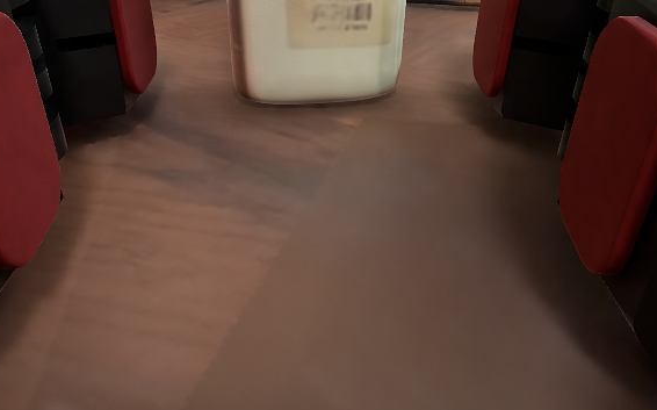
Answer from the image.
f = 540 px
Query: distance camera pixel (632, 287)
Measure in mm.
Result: 72 mm
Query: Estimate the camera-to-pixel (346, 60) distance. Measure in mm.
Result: 150 mm
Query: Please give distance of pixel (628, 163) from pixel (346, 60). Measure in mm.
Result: 94 mm
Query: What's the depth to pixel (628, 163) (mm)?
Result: 70 mm
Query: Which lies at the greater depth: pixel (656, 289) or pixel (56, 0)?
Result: pixel (56, 0)
